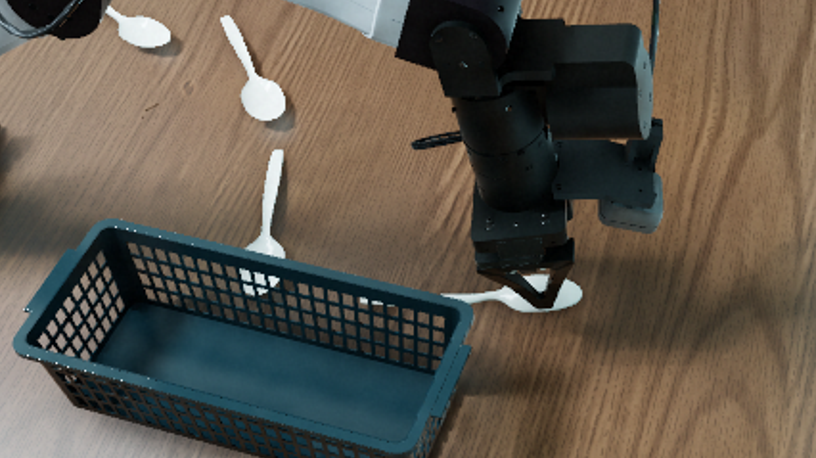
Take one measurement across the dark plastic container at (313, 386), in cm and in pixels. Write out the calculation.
Physical span ≈ 13.7 cm
Edge pixels: (215, 444), (266, 255)
Span in the image = √((266 − 215)² + (444 − 255)²) = 196 px
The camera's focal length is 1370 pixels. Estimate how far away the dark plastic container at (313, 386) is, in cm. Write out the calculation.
Depth = focal length × physical span / span in the image = 1370 × 13.7 / 196 = 95.8 cm
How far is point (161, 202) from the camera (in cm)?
111.8
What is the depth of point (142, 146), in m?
1.163
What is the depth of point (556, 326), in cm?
101.5
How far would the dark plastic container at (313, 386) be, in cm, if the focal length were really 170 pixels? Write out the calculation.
Depth = focal length × physical span / span in the image = 170 × 13.7 / 196 = 11.9 cm
